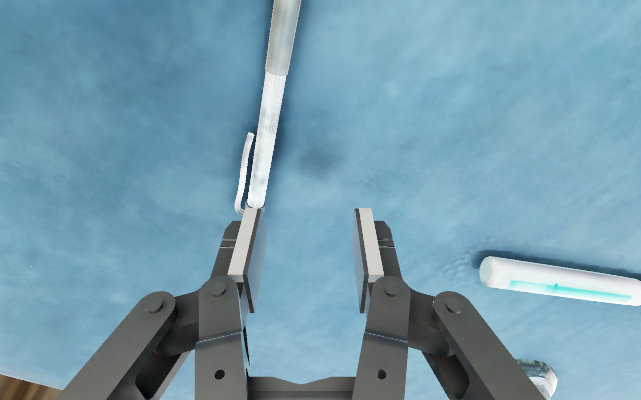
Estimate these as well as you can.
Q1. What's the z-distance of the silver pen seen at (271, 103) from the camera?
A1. 0.157 meters

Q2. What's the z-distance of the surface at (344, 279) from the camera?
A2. 0.240 meters

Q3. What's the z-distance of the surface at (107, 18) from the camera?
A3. 0.144 meters

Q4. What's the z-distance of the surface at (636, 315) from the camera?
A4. 0.269 meters

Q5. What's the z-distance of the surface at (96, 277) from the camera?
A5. 0.235 meters

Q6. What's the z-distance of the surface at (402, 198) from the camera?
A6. 0.200 meters

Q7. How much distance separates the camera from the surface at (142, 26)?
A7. 0.146 meters

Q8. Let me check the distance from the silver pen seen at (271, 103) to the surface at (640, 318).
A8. 0.305 meters

